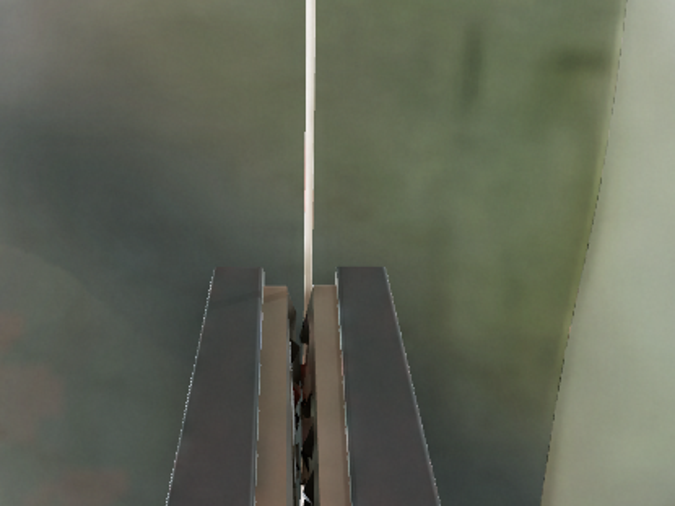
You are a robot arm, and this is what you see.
the spot at pixel (597, 431) → the thin off-white rod @ (311, 100) length (cm)	8
the spot at pixel (617, 453) → the spot at pixel (646, 212) length (cm)	3
the spot at pixel (662, 371) → the spot at pixel (270, 384) length (cm)	8
